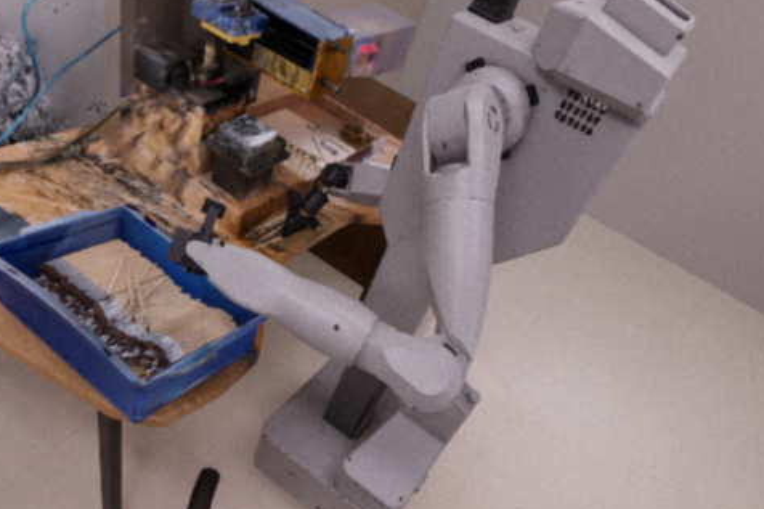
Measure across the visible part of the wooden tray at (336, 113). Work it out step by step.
True size ≈ 42.1 cm
Edges: (274, 99), (375, 150)
Size in the image = √((375 − 274)² + (150 − 99)²) = 113 px
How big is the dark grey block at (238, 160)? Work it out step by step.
True size ≈ 20.4 cm
Edges: (220, 187), (265, 125)
Size in the image = √((265 − 220)² + (187 − 125)²) = 77 px
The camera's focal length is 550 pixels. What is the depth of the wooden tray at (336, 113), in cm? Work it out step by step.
Depth = focal length × true size / size in the image = 550 × 42.1 / 113 = 204.9 cm
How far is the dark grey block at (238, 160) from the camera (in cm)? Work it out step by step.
Depth = focal length × true size / size in the image = 550 × 20.4 / 77 = 145.7 cm
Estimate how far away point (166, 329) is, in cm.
111.4
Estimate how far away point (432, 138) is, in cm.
91.6
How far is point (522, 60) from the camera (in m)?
0.953
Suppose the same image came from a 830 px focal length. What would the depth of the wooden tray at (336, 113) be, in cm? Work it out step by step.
Depth = focal length × true size / size in the image = 830 × 42.1 / 113 = 309.2 cm
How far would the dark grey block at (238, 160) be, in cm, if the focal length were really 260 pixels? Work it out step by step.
Depth = focal length × true size / size in the image = 260 × 20.4 / 77 = 68.9 cm
